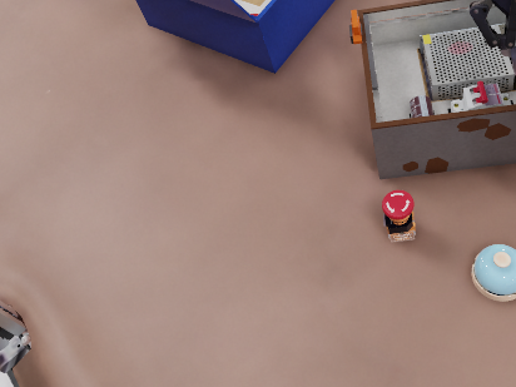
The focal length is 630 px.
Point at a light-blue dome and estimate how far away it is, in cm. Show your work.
Location: (501, 264)
Edges: (500, 244), (500, 301)
Size in the image = 301 - 244 = 57 px
Actual size ≈ 6.6 cm
Depth = focal length * actual size / size in the image = 630 * 6.6 / 57 = 72.9 cm
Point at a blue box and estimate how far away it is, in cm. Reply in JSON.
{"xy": [221, 0], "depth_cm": 91.3}
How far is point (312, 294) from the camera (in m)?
0.795
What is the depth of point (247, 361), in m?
0.759
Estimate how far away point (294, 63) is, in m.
1.056
